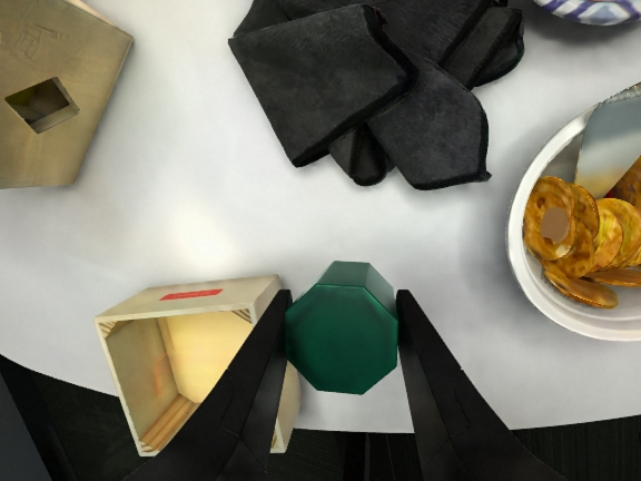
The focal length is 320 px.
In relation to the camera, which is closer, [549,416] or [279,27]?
[279,27]

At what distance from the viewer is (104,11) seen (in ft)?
0.88

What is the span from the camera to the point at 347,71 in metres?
0.21

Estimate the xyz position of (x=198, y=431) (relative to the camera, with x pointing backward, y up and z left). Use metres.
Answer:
(-0.077, -0.045, 0.028)

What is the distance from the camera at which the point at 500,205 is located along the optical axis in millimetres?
246

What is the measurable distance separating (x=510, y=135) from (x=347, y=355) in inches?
8.70

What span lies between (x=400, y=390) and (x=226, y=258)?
8.01 inches

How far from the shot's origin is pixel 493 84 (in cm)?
22.8

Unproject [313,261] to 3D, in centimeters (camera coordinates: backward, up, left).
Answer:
(-28.5, -1.8, 0.5)

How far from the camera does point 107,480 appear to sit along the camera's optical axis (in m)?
1.49

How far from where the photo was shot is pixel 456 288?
26.8cm

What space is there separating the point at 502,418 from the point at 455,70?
0.30 metres

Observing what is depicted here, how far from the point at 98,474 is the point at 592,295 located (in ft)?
6.55

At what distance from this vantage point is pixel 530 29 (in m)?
0.22

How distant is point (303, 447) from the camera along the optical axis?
127.5 cm

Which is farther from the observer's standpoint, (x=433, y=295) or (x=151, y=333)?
(x=151, y=333)

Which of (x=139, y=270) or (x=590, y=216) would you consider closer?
(x=590, y=216)
